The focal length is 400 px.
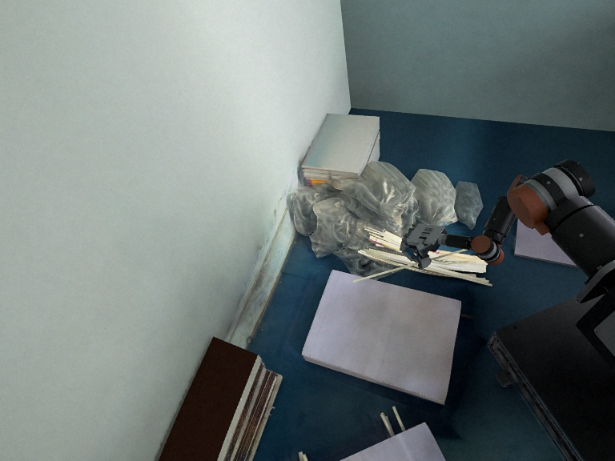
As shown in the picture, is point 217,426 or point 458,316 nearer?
point 217,426

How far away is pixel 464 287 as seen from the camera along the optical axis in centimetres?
172.2

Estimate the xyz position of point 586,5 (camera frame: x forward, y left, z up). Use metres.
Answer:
(1.665, -1.174, 0.948)

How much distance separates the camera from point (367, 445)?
1.442 m

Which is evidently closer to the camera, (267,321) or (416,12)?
(267,321)

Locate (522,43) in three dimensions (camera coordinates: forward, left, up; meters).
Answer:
(1.874, -1.018, 0.885)

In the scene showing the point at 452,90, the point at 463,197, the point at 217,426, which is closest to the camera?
the point at 217,426

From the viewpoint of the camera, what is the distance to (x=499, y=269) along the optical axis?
5.718 feet

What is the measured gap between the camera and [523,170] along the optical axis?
2.027 meters

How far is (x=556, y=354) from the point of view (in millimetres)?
1174

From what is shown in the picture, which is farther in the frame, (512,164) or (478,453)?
(512,164)

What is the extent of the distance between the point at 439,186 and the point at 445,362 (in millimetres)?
822

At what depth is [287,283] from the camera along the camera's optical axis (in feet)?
6.182

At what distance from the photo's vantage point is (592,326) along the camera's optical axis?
3.249 feet

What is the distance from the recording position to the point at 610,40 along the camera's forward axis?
1.739 m

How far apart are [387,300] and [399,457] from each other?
0.576 metres

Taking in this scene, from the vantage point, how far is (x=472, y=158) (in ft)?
6.986

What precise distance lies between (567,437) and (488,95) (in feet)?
5.605

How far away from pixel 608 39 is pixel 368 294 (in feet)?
5.054

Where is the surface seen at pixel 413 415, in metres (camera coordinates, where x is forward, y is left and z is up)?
(1.472, -0.395, -0.689)

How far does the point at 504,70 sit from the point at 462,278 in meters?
1.105

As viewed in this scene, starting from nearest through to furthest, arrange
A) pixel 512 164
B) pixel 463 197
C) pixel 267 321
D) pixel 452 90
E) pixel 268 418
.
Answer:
pixel 268 418
pixel 267 321
pixel 463 197
pixel 512 164
pixel 452 90

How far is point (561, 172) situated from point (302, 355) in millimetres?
1158
